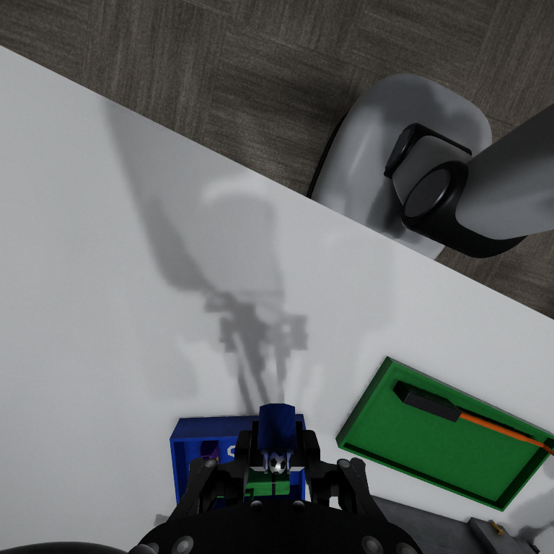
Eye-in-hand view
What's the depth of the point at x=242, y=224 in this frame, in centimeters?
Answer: Approximately 20.7 cm
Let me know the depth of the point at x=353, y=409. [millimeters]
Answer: Approximately 249 mm
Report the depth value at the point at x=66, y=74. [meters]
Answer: Approximately 0.804 m
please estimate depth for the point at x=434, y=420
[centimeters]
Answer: Approximately 25.3 cm
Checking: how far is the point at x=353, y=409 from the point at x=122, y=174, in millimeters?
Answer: Approximately 354 mm
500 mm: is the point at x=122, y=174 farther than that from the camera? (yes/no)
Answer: No
